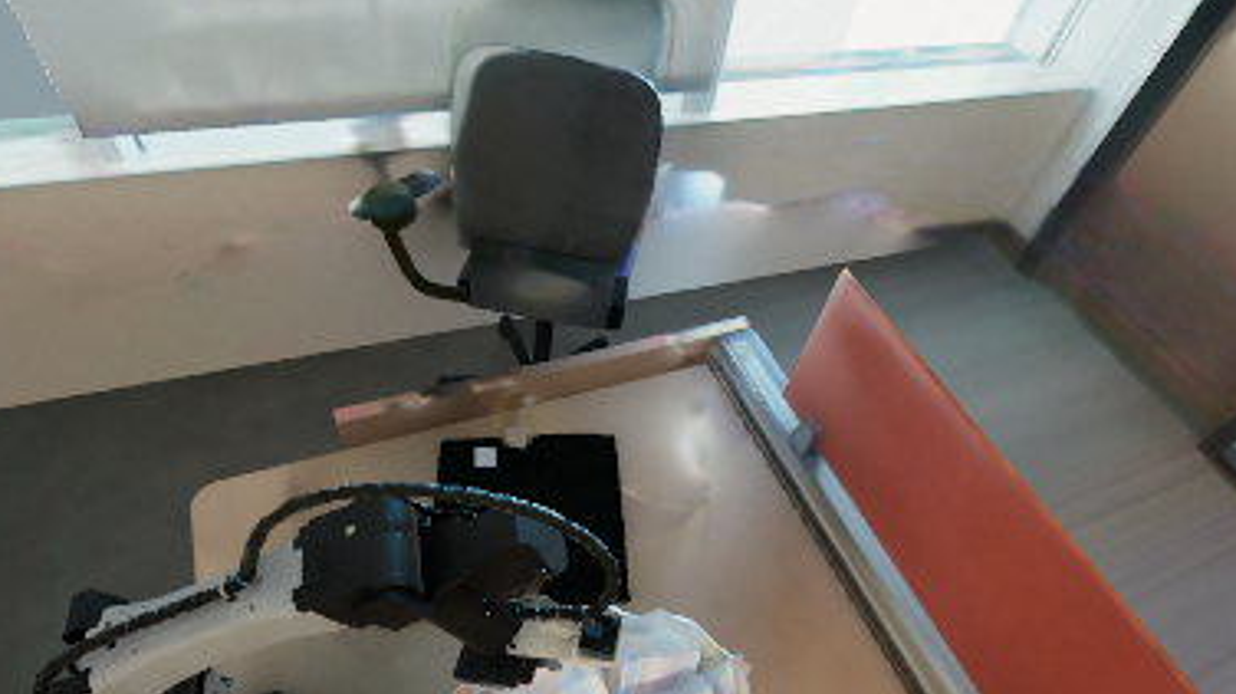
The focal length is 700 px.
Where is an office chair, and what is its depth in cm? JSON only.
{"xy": [517, 205], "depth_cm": 154.8}
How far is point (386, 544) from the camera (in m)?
0.475
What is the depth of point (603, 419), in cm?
128.7
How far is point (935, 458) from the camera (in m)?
0.955
